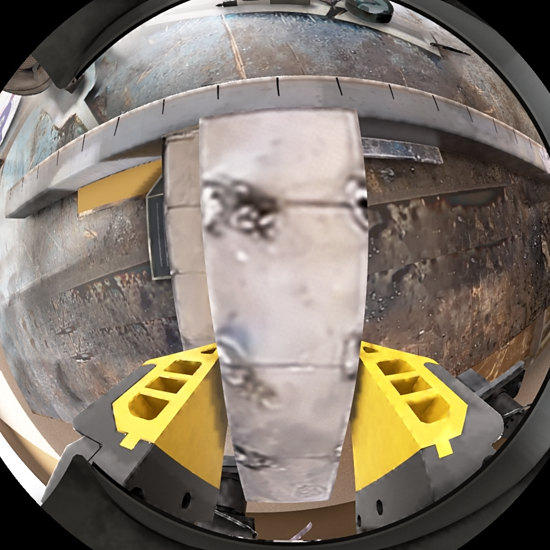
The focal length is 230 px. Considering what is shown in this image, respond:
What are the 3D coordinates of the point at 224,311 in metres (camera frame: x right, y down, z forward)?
(-0.015, 0.011, 0.065)

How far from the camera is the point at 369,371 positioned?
62 mm

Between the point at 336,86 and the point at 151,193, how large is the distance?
0.200 metres

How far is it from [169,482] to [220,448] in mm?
40

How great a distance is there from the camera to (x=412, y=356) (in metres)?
0.066

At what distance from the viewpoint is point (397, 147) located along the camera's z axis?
0.184 meters

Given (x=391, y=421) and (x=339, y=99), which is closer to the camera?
(x=391, y=421)

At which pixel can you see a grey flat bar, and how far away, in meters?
(414,151), 0.183 meters

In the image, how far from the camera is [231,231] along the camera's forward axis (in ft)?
0.202

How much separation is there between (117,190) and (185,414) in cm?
24.8

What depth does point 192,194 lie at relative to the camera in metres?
0.149

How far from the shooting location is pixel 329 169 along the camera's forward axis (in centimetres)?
5.7

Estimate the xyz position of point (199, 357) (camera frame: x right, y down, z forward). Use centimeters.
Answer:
(-2.7, 3.0, 7.5)

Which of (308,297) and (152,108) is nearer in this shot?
(308,297)

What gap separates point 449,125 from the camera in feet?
0.463

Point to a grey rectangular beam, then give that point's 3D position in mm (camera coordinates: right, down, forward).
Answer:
(386, 105), at (98, -149, 143)

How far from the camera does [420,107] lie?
0.461 feet

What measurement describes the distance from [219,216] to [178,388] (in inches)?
2.18

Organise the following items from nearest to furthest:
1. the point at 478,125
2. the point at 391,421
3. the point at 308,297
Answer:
1. the point at 391,421
2. the point at 308,297
3. the point at 478,125
